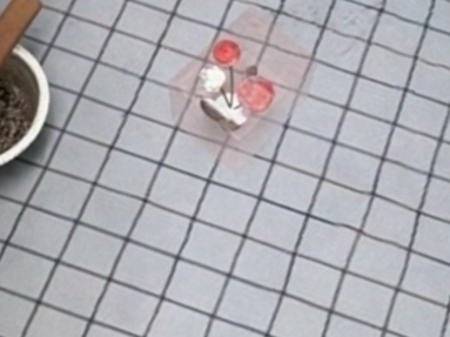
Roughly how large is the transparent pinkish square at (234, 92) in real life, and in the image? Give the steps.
Physical size ≈ 13.0 cm
Edges: (192, 137), (289, 36)
Size in the image = √((289 − 192)² + (137 − 36)²) = 140 px
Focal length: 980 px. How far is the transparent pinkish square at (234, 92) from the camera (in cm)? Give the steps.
Depth = focal length × physical size ÷ size in the image = 980 × 13.0 ÷ 140 = 91.0 cm
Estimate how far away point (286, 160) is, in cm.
92.2
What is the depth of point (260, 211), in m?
0.897
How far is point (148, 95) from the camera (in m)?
0.939
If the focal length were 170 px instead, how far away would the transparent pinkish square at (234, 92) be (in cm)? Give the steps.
Depth = focal length × physical size ÷ size in the image = 170 × 13.0 ÷ 140 = 15.8 cm
